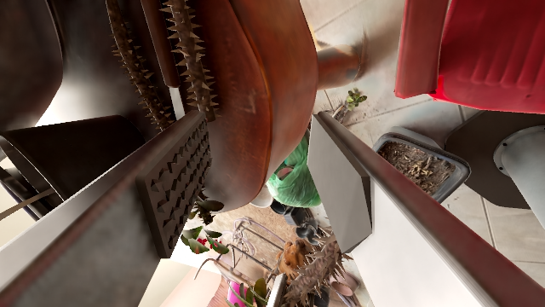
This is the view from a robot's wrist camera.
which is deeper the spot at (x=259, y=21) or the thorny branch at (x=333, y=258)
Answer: I think the spot at (x=259, y=21).
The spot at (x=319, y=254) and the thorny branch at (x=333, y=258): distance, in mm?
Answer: Close to 11 millimeters.
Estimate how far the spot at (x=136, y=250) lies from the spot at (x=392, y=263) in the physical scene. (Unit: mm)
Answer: Approximately 49 millimeters.
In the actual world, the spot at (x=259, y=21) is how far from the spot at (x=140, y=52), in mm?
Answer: That's roughly 149 millimeters.
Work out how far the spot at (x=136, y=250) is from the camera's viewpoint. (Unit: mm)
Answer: 42 millimeters.
